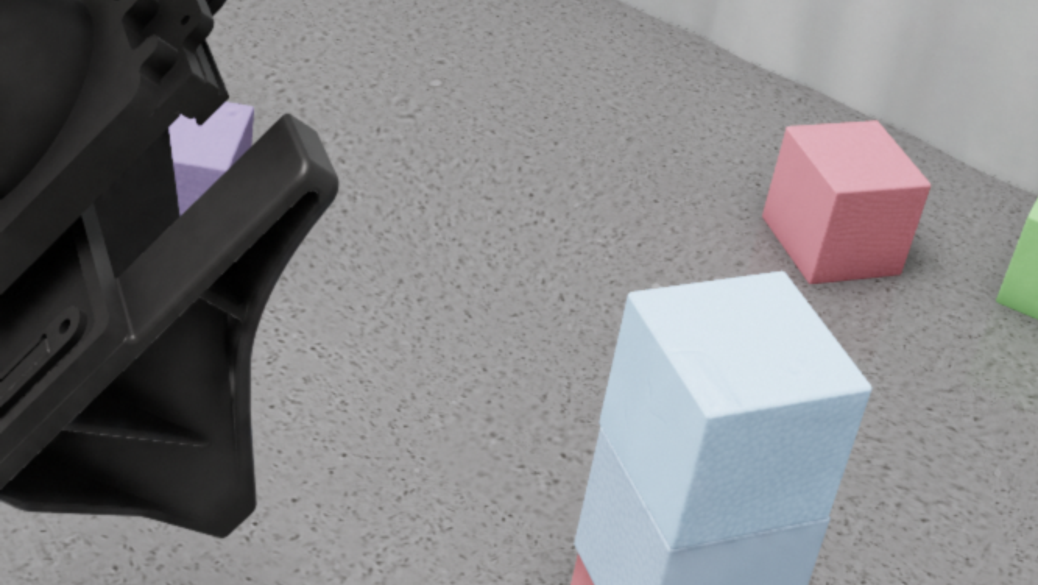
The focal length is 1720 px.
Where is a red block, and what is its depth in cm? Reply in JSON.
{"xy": [879, 198], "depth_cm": 80.5}
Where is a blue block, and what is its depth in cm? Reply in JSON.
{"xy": [742, 395], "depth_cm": 49.1}
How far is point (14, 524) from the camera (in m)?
0.621
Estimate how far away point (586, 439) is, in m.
0.709
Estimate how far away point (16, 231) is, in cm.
34.9
